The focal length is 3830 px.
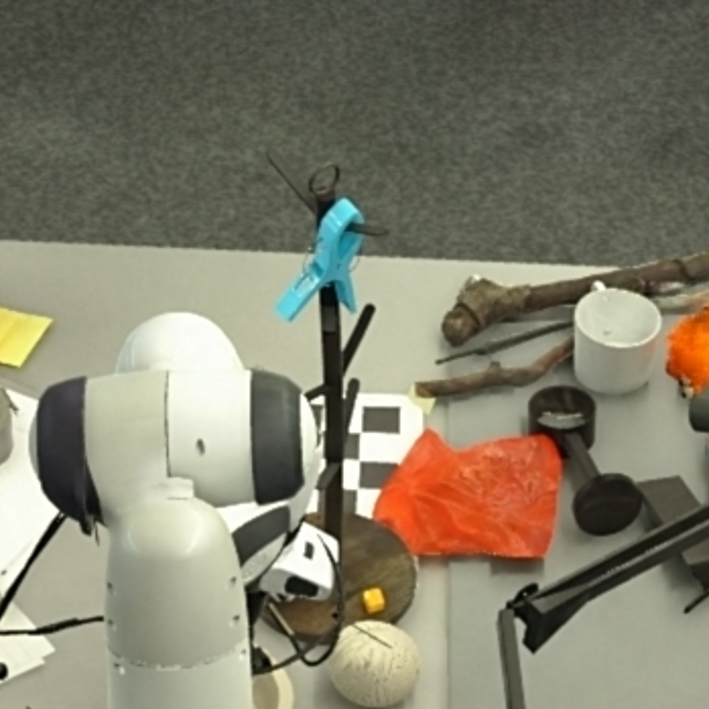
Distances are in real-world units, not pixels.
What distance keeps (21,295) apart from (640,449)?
2.254 ft

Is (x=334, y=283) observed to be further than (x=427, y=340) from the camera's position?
No

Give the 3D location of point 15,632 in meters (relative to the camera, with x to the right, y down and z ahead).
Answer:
(-0.280, 0.229, 3.157)

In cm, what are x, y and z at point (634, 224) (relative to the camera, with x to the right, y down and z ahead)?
(38.8, -18.0, 529.3)

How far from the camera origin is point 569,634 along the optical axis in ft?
12.26

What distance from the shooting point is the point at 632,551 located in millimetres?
3192

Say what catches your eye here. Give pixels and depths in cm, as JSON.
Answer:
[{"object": "blue clip", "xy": [324, 265], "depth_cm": 344.8}, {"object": "orange red plastic bag", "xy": [480, 478], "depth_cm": 385.0}]

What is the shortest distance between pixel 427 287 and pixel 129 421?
121.9 centimetres

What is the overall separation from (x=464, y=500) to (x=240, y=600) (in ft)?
3.04

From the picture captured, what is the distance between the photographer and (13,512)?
3843 mm

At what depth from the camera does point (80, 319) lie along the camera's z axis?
13.312 ft

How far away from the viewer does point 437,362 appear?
3.96 metres

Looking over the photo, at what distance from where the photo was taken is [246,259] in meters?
4.13

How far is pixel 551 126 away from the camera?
5.44 meters

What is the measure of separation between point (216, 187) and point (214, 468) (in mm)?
2440

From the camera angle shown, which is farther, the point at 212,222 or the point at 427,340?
the point at 212,222

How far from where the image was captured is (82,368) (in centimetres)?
400.4

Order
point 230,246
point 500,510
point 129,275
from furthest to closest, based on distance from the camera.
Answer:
point 230,246, point 129,275, point 500,510
